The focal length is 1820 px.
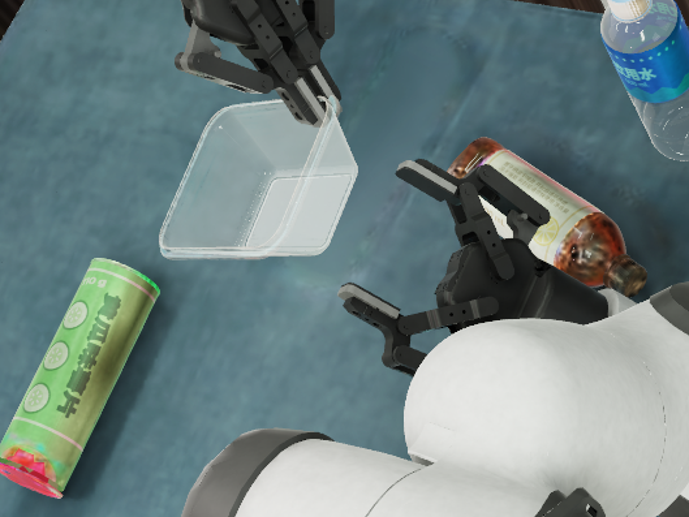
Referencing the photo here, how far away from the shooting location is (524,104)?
1.599 metres

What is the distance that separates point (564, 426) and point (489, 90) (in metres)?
0.823

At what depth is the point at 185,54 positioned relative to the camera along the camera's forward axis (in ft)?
3.679

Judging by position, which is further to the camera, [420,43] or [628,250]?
[420,43]

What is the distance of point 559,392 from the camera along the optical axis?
32.81 inches

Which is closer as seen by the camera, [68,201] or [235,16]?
[235,16]

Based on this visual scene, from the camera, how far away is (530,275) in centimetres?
119.5

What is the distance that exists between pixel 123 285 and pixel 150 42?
0.322 meters

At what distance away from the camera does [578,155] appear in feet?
5.087

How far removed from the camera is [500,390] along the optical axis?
833 millimetres

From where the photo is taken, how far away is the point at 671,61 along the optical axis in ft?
4.541

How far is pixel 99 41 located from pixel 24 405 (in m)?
0.443

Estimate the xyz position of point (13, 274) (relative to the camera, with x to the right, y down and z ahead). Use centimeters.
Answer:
(-31.7, 1.5, 174.1)

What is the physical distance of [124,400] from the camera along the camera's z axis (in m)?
1.617

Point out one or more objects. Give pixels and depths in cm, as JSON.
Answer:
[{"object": "clear water bottle", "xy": [640, 52], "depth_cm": 136.8}, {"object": "clear plastic tub", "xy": [279, 177], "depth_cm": 126.1}, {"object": "green chip tube", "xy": [112, 328], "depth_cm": 159.2}]

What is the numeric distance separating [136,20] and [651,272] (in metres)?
0.643

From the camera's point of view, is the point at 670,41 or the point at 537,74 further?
the point at 537,74

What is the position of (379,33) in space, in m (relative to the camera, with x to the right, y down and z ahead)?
(0.033, -0.211, 1.704)
